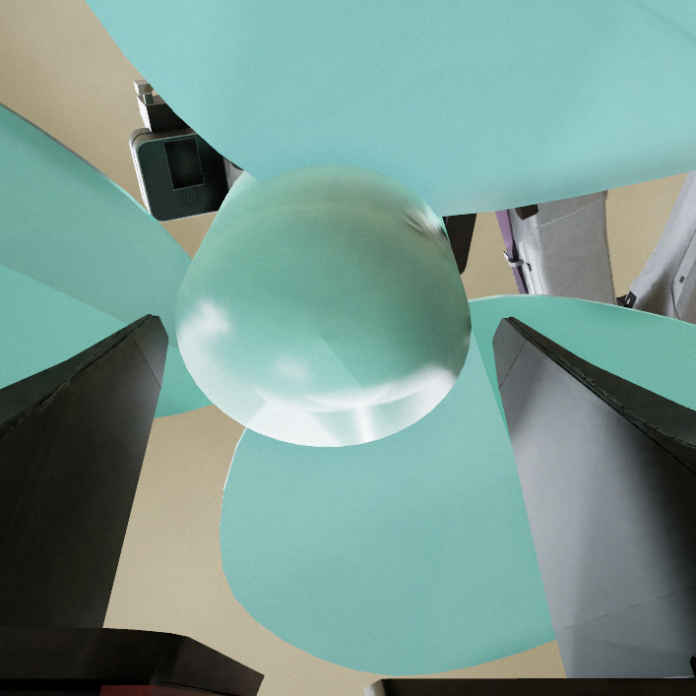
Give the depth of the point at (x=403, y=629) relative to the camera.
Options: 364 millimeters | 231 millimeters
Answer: 231 millimeters
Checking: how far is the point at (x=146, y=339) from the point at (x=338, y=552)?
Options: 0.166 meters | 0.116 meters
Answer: 0.116 meters
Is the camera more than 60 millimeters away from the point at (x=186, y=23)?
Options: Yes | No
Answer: Yes
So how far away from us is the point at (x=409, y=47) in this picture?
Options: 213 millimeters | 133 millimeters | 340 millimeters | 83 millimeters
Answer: 133 millimeters
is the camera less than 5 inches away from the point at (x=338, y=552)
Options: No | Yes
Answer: No
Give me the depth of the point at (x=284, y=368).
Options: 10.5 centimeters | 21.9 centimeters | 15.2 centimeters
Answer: 15.2 centimeters
